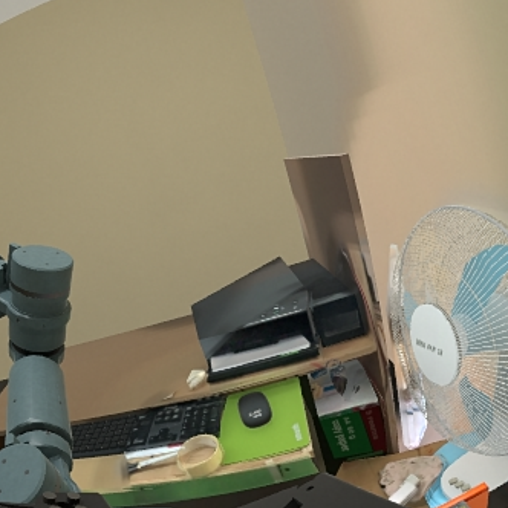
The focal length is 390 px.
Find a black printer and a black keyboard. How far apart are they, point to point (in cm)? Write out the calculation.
Black printer: at (230, 323), depth ≈ 81.0 cm
Black keyboard: at (130, 432), depth ≈ 71.7 cm
Difference in the image plane ≈ 30.0 cm
Depth difference = 81.0 - 71.7 = 9.3 cm
Distance = sqrt(difference in the image plane^2 + depth difference^2) = sqrt(30.0^2 + 9.3^2) = 31.4 cm
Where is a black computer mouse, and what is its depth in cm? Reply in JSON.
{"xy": [257, 413], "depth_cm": 66.2}
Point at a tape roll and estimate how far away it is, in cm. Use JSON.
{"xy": [192, 444], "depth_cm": 63.1}
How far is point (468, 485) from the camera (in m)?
0.576
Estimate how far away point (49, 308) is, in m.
0.385
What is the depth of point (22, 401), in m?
0.299
